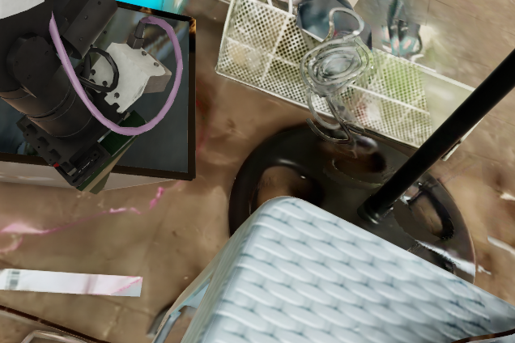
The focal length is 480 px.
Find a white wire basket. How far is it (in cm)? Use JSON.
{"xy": [267, 58], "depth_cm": 100.1}
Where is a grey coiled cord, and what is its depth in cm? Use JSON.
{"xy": [327, 65], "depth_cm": 81.5}
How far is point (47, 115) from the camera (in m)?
0.436
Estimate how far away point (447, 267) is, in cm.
88.6
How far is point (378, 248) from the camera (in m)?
0.349
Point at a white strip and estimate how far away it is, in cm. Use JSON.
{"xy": [114, 285], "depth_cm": 74.8}
